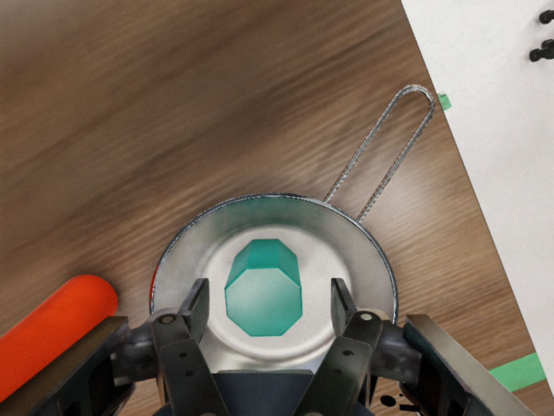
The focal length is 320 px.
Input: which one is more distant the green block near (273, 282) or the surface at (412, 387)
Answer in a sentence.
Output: The green block near (273, 282) is farther.
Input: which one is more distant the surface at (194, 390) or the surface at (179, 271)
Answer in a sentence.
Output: The surface at (179, 271) is farther.
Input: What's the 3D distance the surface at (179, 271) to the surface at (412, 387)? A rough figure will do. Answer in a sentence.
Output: My estimate is 5 inches.
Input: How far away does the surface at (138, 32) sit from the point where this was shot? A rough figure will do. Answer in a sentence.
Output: It's 7 inches away.
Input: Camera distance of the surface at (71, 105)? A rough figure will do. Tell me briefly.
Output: 7 inches or so.
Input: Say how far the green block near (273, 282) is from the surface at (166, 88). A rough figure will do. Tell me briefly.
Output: Estimated: 5 inches.
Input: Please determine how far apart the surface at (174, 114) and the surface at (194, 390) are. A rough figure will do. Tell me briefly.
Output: 5 inches
